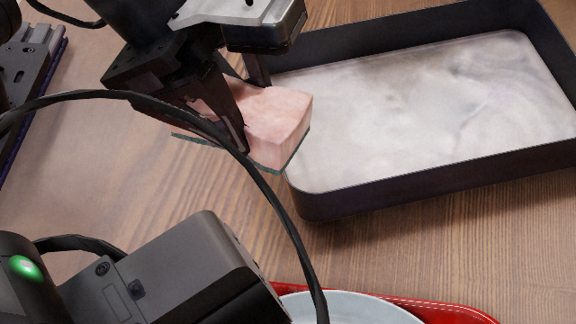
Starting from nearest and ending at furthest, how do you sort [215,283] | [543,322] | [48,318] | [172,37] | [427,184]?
[48,318] → [215,283] → [172,37] → [543,322] → [427,184]

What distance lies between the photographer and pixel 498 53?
0.957m

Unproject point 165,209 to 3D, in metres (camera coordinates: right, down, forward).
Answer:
(-0.097, 0.037, 0.854)

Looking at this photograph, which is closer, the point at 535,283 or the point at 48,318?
the point at 48,318

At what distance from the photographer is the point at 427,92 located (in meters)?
0.926

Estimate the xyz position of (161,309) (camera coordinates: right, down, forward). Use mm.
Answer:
(-54, 62, 460)

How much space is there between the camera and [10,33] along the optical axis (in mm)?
806

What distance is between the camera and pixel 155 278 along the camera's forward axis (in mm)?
469

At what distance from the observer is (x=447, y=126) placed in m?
0.896

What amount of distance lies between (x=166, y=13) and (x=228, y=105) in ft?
0.229

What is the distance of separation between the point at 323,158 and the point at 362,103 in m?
0.073

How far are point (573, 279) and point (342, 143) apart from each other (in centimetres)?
21.4

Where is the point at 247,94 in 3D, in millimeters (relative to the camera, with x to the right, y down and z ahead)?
(-27, -46, 726)

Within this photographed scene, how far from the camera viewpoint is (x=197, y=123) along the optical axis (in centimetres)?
54.0

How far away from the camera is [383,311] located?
0.756 meters

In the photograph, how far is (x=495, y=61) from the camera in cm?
95.0

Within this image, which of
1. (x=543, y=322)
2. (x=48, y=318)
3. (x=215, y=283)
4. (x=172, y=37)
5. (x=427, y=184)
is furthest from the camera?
(x=427, y=184)

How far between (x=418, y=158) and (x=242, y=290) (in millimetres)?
419

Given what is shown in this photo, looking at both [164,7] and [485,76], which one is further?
[485,76]

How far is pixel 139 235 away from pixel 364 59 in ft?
0.864

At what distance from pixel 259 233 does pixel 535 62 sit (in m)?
0.299

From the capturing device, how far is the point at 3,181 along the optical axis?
0.876 meters

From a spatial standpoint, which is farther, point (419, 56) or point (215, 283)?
point (419, 56)
